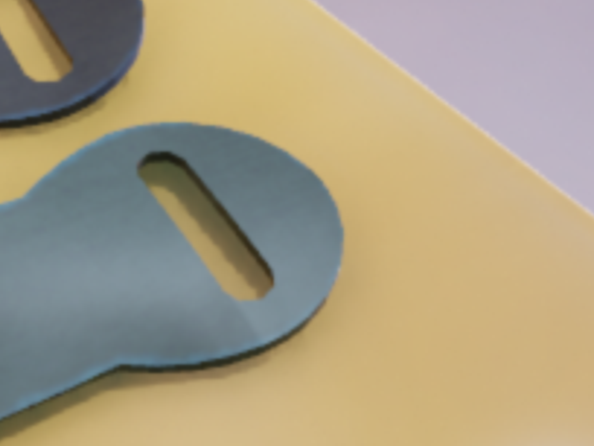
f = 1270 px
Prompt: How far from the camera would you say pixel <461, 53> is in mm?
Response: 932

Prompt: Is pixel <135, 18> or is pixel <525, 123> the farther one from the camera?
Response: pixel <525, 123>

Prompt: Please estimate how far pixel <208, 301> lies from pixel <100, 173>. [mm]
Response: 18

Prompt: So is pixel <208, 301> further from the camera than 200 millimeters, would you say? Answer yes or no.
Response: no

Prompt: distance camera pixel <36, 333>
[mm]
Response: 110

